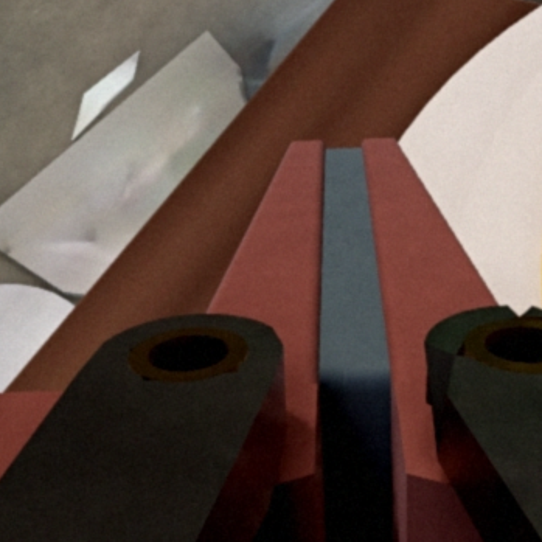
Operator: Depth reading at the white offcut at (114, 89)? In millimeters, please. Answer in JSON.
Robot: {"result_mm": 694}
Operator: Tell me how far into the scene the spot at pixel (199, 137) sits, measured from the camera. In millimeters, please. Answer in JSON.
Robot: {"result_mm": 636}
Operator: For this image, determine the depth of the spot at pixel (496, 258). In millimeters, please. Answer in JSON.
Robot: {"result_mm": 160}
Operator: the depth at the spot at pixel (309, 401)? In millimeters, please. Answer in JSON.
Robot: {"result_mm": 48}
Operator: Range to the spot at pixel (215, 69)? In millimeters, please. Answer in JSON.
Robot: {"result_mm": 671}
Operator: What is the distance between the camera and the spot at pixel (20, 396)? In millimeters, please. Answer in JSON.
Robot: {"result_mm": 51}
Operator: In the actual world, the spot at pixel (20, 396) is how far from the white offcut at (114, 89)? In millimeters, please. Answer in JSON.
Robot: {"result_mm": 668}
